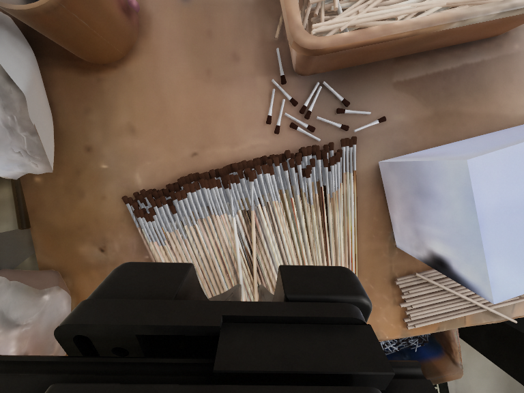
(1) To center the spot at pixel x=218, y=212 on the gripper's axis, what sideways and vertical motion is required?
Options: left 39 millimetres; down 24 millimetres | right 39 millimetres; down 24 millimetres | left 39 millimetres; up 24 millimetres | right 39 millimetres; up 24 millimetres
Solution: left 39 millimetres; up 24 millimetres
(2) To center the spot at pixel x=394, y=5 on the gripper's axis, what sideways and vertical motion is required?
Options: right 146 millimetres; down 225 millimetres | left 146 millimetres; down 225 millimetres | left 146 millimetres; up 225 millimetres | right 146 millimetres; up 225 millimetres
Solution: right 146 millimetres; up 225 millimetres
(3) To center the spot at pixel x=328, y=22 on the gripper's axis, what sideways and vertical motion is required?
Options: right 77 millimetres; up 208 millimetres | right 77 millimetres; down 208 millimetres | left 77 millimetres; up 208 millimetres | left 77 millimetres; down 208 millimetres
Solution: right 77 millimetres; up 208 millimetres
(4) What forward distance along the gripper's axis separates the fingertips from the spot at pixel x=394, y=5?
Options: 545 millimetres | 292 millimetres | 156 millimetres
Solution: 156 millimetres
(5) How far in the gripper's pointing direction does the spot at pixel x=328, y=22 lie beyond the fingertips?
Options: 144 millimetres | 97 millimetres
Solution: 144 millimetres
